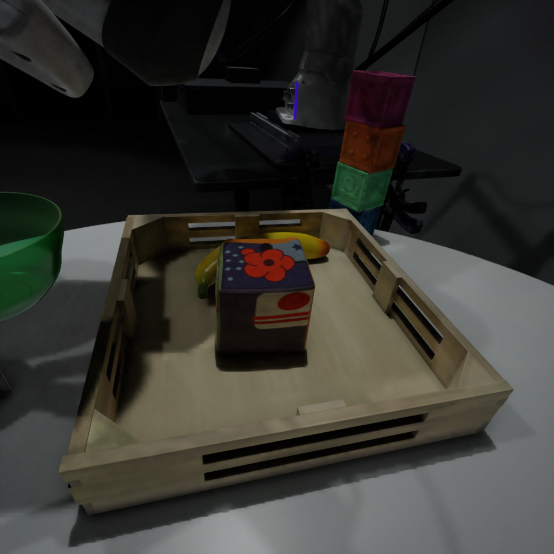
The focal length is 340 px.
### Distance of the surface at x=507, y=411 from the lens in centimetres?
28.5 centimeters

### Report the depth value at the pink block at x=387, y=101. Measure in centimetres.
39.5 centimeters

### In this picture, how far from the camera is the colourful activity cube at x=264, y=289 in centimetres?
26.6 centimeters

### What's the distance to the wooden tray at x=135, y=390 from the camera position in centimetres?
26.9 centimeters

